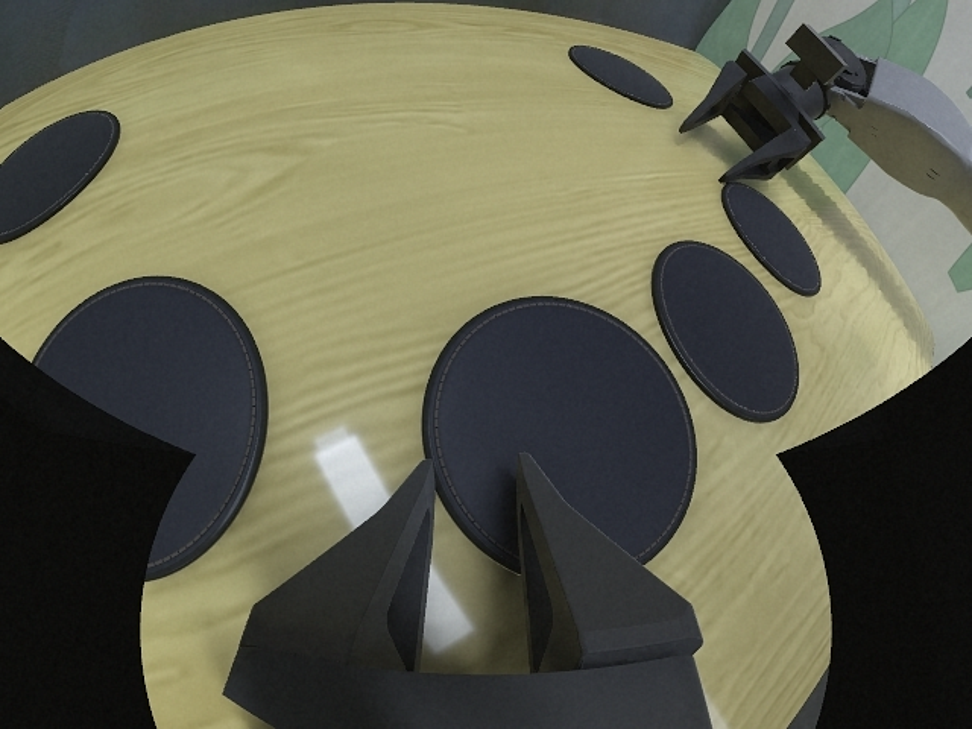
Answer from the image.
side shift to align with the surface at x=541, y=242 (inches): 1 right
TCP approach distance the black coaster at x=740, y=207 (inches): 8
the surface at x=761, y=157 fingertip range (inches): 13
the black coaster at x=740, y=207 L-R distance from jaws (inches): 8 right
